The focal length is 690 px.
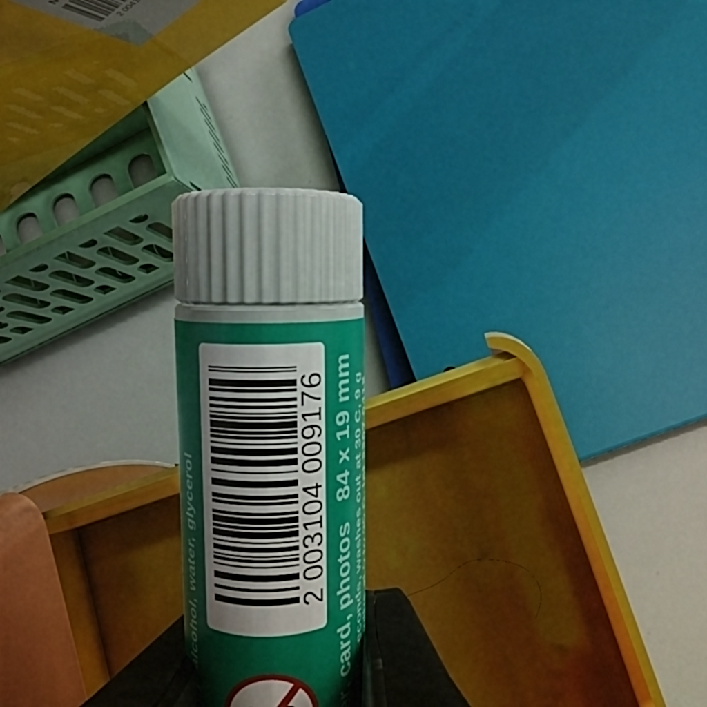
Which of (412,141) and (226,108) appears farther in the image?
(226,108)

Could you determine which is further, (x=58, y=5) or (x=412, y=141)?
(x=412, y=141)

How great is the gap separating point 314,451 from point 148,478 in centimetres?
10.1

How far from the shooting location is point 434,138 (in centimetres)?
29.9

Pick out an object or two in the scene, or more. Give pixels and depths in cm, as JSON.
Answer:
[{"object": "glue stick", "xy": [274, 308], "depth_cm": 6.2}]

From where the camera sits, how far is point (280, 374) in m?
0.062

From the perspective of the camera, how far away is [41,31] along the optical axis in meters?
0.198

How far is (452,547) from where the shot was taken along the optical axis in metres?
0.210

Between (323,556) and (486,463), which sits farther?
(486,463)

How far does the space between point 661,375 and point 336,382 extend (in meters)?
0.226

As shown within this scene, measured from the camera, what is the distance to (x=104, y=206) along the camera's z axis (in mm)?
257

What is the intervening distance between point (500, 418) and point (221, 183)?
0.172 meters

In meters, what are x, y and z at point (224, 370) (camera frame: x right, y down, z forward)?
(-0.012, 0.002, 0.063)

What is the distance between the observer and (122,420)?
34.8 centimetres

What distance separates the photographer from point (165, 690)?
65 millimetres

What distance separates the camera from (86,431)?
352mm

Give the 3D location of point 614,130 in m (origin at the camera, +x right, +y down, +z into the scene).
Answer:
(0.106, -0.090, 0.279)

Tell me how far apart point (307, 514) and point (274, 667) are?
0.050 feet
